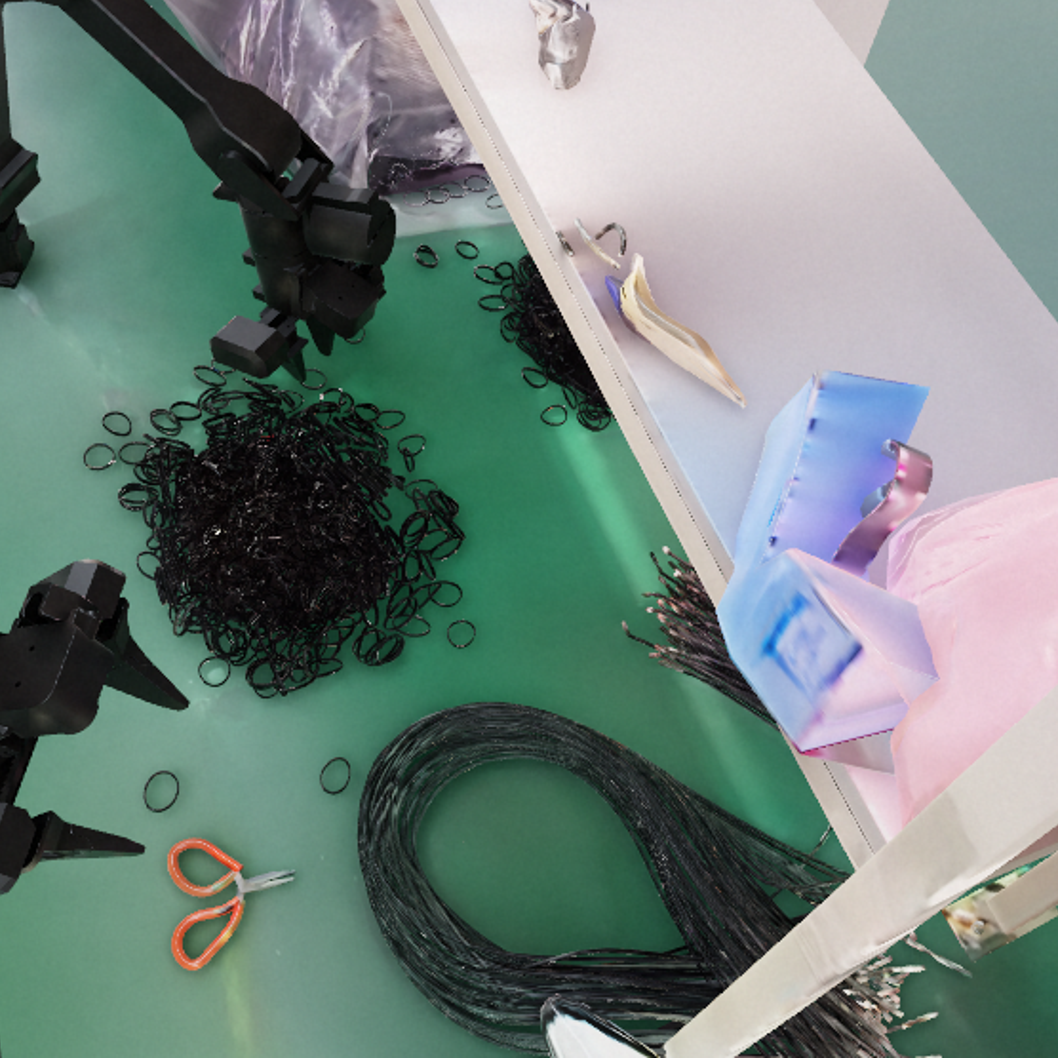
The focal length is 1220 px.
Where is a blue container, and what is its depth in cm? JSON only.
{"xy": [805, 621], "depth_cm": 58.5}
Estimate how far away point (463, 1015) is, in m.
0.913
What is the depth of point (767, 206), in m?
0.859
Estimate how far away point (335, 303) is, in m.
1.102
